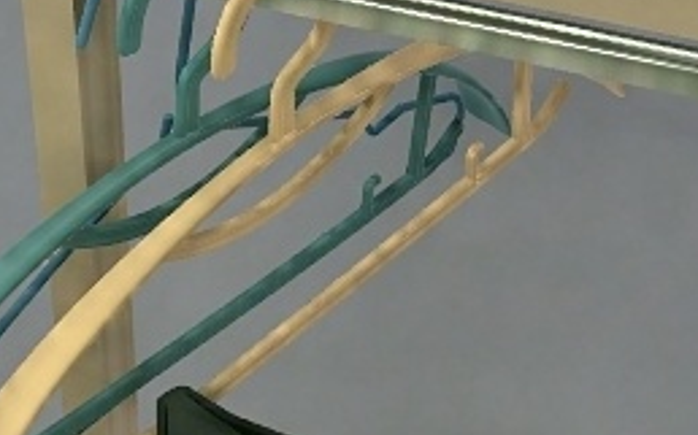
The camera is separated from pixel (423, 225) by 73 cm.
The Euclidean distance from pixel (85, 125) to pixel (79, 22) measures 4 cm.
The 3D distance between pixel (423, 225) and the light orange hanger at (28, 393) comes to 22 cm.
Measured point to point, pixel (33, 49) and pixel (171, 120) are 7 cm apart.
Along the camera's viewing axis, pixel (569, 63) is 54 cm out.
The light orange hanger at (28, 393) has a depth from the camera of 57 cm.
In camera coordinates, pixel (282, 133) has a depth of 61 cm.
The image puts pixel (33, 49) at a depth of 58 cm.
